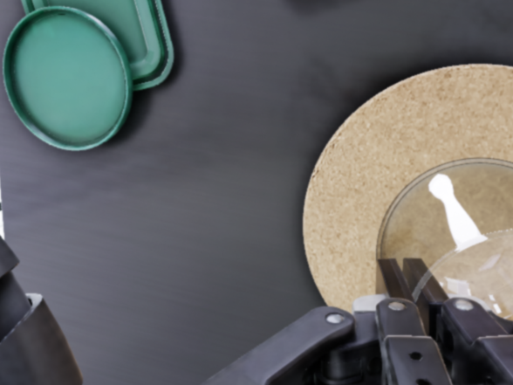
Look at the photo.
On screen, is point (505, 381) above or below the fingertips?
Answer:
Below.
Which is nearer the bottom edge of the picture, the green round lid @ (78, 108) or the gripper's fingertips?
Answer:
The gripper's fingertips.
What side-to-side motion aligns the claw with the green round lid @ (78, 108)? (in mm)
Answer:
181 mm to the left.
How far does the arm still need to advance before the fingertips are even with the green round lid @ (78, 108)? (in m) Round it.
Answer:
0.12 m.
